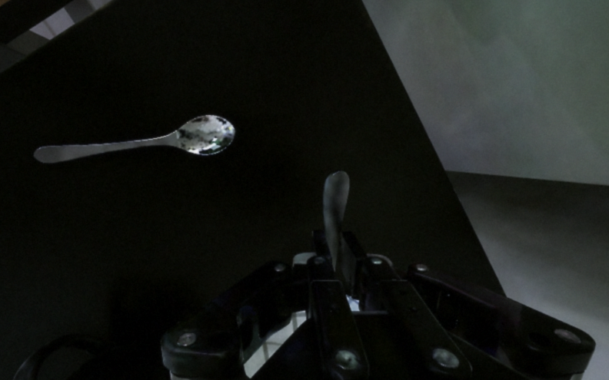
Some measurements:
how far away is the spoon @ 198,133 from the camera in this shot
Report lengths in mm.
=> 251 mm
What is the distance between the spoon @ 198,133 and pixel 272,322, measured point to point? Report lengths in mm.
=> 192 mm
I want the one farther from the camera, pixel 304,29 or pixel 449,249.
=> Pixel 449,249
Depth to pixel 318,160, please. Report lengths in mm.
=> 270 mm
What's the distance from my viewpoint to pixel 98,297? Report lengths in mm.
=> 258 mm
